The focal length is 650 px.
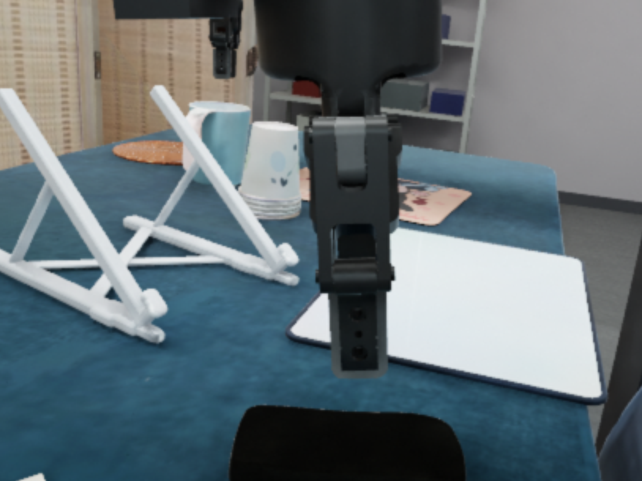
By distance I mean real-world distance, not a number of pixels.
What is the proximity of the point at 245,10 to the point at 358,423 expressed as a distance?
1.123 m

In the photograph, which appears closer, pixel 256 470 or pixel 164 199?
pixel 256 470

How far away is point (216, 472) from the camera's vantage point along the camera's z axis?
331mm

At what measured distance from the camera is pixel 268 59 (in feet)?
0.801

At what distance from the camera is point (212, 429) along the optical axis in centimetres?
36.3

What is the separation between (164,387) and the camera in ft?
1.313

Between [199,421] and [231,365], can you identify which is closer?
[199,421]

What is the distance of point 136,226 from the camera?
0.654 meters

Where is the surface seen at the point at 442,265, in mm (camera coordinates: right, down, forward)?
(117, 24, 615)

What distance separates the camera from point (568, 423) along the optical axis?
38.5 centimetres

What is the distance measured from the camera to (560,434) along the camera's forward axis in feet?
1.226

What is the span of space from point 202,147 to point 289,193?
161 mm

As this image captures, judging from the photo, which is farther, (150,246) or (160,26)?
(160,26)

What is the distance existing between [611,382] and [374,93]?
2.586 ft

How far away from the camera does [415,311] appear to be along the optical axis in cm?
51.3

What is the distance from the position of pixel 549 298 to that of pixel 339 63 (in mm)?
398

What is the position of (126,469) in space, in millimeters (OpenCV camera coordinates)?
(-94, 111, 330)

